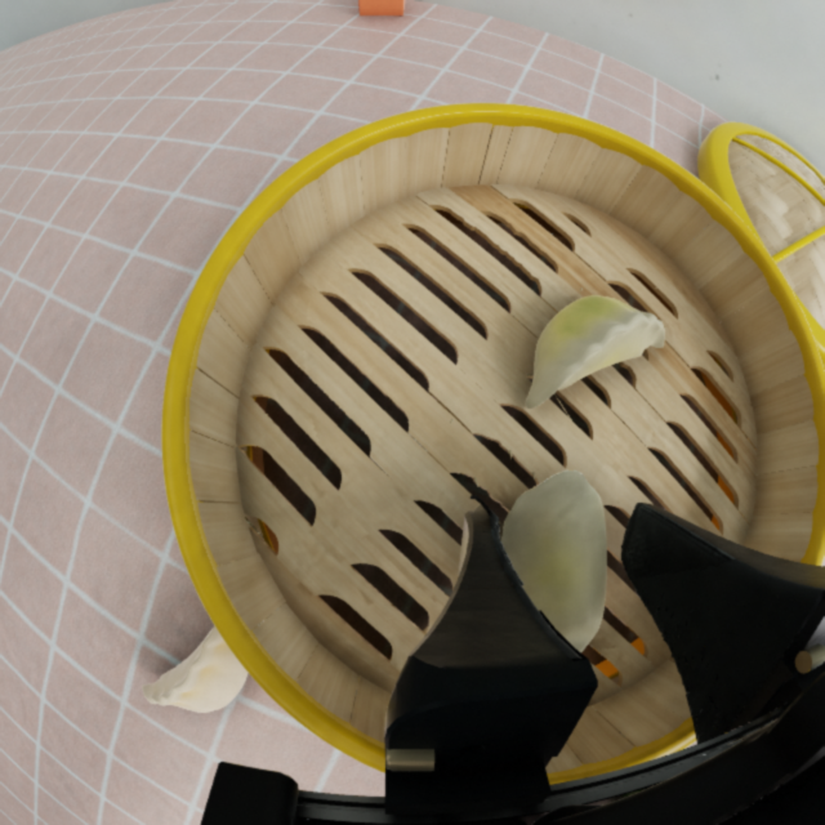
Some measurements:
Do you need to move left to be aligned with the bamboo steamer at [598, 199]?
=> No.
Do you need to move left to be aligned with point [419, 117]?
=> Yes.
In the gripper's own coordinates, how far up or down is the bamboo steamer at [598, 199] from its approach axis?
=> It's 108 millimeters up in the gripper's frame.
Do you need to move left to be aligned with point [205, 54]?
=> Yes.
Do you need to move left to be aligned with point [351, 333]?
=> Yes.
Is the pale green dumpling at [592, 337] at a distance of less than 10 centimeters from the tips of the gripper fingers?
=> Yes.
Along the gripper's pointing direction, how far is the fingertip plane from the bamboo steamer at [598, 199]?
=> That'd be 72 millimeters.
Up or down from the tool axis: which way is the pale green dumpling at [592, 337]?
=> Go up.
